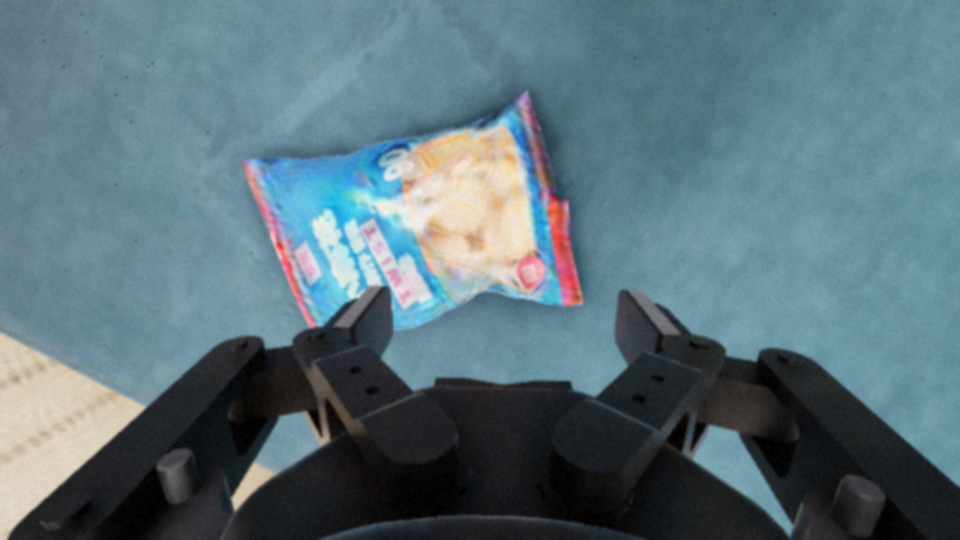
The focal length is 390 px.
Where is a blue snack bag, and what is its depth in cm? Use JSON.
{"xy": [372, 219], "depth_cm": 20.8}
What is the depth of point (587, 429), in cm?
6.2
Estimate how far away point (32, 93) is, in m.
0.24
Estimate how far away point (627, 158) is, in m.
0.23
